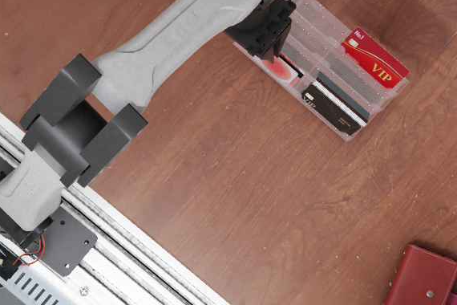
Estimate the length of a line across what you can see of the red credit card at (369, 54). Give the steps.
Actual size: about 8.5 cm
Edge pixels: (348, 36), (400, 81)
Size in pixels = sqrt((400 - 348)^2 + (81 - 36)^2) = 69 px
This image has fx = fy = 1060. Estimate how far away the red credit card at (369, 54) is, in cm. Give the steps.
Distance from the camera = focal length * actual size / size in pixels = 1060 * 8.5 / 69 = 130.6 cm
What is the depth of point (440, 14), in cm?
140.3
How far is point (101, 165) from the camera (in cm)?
99.7
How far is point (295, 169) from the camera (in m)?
1.394
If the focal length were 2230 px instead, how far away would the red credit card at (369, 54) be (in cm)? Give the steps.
Distance from the camera = focal length * actual size / size in pixels = 2230 * 8.5 / 69 = 274.7 cm
